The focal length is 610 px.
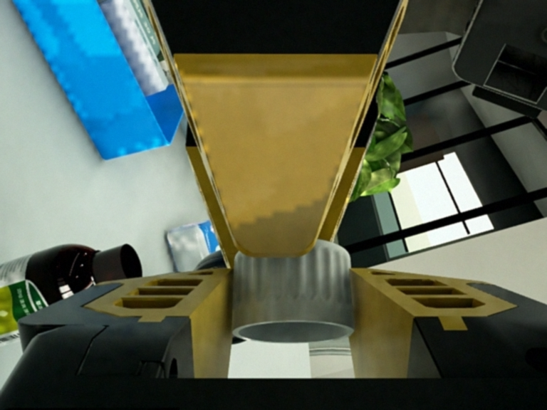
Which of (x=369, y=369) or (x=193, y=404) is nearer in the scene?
(x=193, y=404)

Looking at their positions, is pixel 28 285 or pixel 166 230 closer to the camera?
pixel 28 285

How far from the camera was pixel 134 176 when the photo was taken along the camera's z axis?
0.692m

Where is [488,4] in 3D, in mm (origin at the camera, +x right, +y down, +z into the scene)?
(54, -51, 154)

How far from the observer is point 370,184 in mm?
1024

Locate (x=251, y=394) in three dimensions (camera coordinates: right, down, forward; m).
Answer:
(-0.002, 0.021, 0.068)

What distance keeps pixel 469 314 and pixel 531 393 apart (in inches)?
0.98

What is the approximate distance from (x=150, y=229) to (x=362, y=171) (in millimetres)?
387

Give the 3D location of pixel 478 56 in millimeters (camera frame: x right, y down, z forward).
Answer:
(58, -42, 171)

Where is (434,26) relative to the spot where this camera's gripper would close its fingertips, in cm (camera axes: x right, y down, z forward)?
(4.9, -8.1, 4.7)

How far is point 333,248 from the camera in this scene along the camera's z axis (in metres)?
0.144

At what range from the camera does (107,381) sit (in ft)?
0.231

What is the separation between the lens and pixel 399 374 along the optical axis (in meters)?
0.102

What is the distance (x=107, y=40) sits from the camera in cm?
55.4

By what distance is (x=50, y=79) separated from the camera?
57.2 centimetres

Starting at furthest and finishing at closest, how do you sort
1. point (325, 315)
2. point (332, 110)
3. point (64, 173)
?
point (64, 173), point (325, 315), point (332, 110)

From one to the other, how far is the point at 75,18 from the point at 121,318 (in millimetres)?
515

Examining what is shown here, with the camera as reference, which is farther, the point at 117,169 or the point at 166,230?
the point at 166,230

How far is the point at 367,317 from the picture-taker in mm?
128

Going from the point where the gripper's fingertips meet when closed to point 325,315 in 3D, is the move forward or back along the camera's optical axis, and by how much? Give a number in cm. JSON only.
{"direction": "back", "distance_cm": 2.0}

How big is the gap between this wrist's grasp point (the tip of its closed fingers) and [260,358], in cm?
82.0

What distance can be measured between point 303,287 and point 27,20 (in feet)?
1.670

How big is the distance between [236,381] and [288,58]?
0.059 metres

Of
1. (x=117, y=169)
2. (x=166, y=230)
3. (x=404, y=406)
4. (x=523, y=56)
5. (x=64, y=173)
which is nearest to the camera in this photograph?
(x=404, y=406)

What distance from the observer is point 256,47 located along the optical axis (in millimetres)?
107

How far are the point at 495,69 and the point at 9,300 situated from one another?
28.6 centimetres

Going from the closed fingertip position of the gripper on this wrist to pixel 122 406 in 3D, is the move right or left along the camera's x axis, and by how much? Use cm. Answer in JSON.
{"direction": "left", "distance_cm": 2.1}
